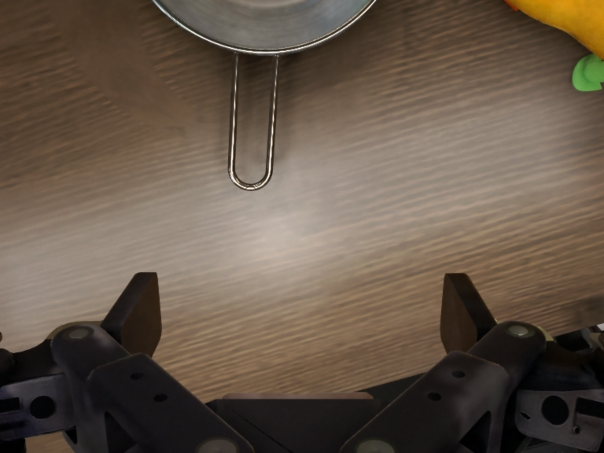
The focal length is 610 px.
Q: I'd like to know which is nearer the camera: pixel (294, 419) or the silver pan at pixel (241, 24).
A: pixel (294, 419)
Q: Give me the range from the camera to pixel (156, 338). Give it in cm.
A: 18.1 centimeters
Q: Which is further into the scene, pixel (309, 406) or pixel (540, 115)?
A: pixel (540, 115)
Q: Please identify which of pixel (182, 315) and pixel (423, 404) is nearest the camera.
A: pixel (423, 404)
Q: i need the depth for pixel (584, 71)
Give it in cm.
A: 31.9 centimeters
